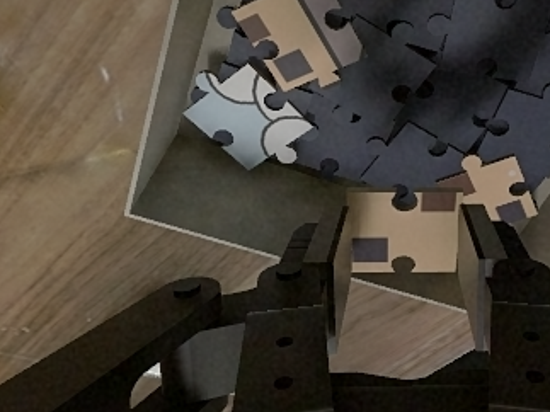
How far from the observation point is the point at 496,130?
19.0 centimetres

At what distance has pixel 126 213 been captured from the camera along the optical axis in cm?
19.1

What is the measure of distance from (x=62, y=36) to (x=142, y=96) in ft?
0.108

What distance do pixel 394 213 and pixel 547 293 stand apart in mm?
60

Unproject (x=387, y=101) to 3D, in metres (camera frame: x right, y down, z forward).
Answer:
(0.039, -0.036, 0.187)

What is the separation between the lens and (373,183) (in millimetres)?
212

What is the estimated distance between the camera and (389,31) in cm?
17.5

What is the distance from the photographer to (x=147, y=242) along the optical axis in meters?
0.276

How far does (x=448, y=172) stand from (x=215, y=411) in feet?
0.405

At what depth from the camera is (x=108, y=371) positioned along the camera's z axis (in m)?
0.095

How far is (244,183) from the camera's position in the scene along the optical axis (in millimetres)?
213

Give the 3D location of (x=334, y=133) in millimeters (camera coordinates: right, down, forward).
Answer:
(23, -27, 202)

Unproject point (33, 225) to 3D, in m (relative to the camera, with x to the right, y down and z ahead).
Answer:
(-0.100, 0.005, 0.280)

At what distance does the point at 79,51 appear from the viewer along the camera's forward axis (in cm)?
21.5

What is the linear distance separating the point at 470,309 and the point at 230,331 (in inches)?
2.21

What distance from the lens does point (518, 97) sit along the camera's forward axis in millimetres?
175
